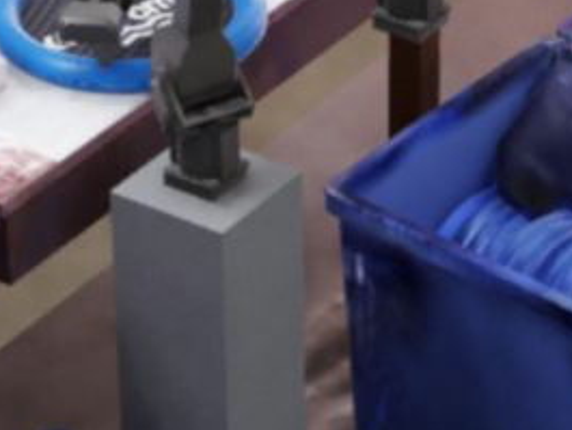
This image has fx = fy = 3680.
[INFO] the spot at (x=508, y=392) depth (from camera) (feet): 14
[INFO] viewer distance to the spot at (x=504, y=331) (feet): 14
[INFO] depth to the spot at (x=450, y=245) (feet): 14
